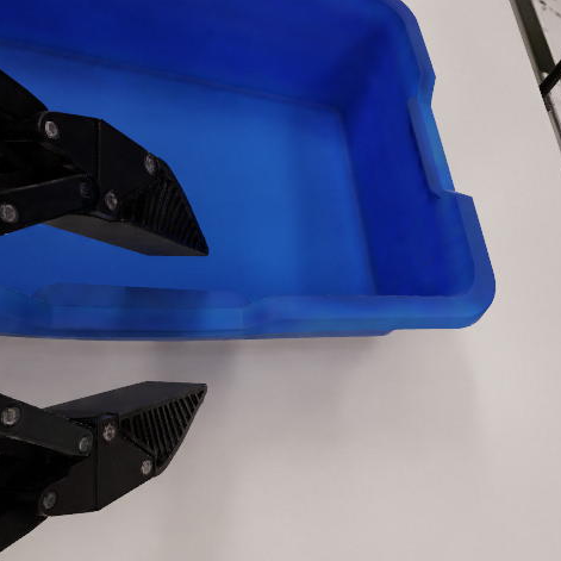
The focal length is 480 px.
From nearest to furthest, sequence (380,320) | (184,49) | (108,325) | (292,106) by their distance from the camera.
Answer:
1. (108,325)
2. (380,320)
3. (184,49)
4. (292,106)

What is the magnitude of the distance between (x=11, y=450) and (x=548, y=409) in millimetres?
300

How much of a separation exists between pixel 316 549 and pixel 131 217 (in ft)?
0.564

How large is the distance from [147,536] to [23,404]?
13.2 centimetres

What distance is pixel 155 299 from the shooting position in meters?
0.188

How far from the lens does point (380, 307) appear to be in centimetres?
19.8

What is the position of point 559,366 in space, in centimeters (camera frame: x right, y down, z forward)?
(19.8, 6.0, 31.0)

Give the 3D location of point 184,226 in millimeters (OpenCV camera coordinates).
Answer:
(-33, -18, 178)

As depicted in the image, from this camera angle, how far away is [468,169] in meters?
0.390

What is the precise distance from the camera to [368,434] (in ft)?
0.823

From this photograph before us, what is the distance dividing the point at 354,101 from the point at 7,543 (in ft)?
1.094

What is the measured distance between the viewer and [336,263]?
302 millimetres

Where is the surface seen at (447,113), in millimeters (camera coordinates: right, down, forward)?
(147, -142, 419)

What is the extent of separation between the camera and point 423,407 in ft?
0.877

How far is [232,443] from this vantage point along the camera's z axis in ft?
0.760

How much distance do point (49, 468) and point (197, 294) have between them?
0.288ft

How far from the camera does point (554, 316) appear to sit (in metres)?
0.333

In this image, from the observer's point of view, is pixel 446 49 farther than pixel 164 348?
Yes

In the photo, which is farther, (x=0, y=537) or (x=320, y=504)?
(x=320, y=504)

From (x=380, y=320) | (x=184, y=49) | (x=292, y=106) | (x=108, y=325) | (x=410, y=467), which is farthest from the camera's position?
(x=292, y=106)

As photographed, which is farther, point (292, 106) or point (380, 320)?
point (292, 106)

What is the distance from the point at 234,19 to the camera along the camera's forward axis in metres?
0.323

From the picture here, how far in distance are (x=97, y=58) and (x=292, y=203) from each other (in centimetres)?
14.7
